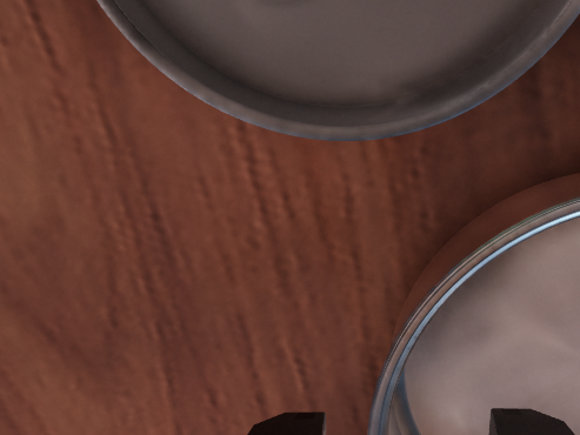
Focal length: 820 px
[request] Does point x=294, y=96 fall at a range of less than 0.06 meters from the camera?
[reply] No
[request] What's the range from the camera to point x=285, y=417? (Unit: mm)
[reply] The camera sees point x=285, y=417 at a depth of 133 millimeters.
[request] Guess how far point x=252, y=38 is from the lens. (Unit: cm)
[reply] The depth of point x=252, y=38 is 10.6 centimeters.
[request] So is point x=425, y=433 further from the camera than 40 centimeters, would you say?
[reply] No
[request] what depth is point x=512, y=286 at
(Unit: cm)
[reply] In camera coordinates, point x=512, y=286 has a depth of 16.4 centimeters.
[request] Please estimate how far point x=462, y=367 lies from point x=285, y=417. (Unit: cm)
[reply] The distance separating point x=462, y=367 and point x=285, y=417 is roughly 5.3 centimeters.
